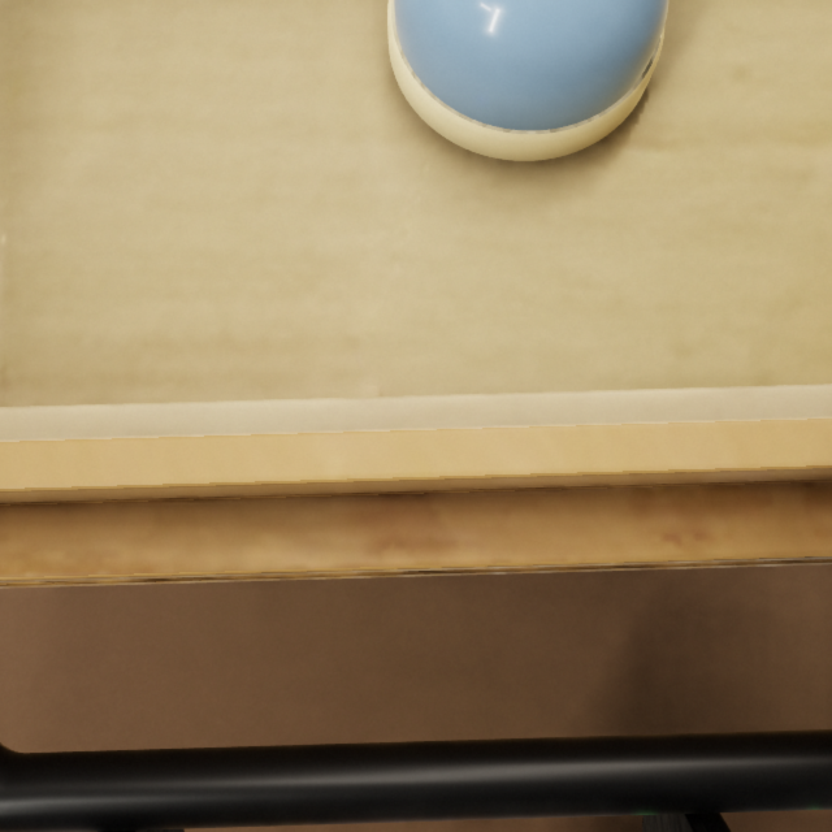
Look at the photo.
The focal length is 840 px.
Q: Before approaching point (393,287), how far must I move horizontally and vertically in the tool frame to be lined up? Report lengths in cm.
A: 0.5 centimetres left, then 9.4 centimetres up
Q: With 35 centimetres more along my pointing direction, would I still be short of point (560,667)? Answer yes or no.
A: no
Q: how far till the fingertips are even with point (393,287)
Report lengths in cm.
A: 4.4 centimetres
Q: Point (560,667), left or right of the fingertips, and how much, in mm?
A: 67 millimetres right
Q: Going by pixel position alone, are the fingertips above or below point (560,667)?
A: below
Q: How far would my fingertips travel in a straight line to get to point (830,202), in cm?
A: 16.0 centimetres
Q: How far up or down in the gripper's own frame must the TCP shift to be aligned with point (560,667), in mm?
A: 75 millimetres down
